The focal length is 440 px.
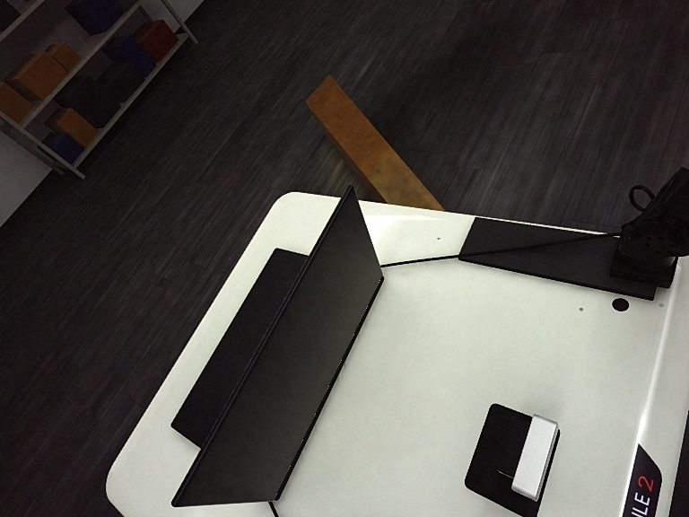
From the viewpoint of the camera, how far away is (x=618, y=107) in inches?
64.83

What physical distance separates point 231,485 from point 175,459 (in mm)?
322

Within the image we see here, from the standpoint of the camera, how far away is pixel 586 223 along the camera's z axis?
1455mm

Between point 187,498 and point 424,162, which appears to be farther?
point 424,162

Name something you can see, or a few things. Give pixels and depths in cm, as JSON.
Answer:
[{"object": "laptop", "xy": [262, 382], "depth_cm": 47.4}]

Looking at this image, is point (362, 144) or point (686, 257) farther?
point (362, 144)

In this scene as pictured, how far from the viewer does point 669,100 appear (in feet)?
5.141

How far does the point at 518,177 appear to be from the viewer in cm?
167.2

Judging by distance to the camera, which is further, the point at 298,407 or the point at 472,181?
the point at 472,181

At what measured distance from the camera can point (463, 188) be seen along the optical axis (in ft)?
5.776

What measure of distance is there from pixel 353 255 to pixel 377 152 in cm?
112.2

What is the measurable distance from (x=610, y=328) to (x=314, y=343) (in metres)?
0.382

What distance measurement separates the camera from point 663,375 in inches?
20.15

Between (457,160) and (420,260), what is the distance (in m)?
1.258

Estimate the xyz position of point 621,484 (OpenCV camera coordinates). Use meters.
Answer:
(0.302, 0.246, 0.476)

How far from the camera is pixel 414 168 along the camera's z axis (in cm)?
193.8

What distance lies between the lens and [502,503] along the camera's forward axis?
0.510 m

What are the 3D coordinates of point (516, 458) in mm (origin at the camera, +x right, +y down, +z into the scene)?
(171, 198, 433)
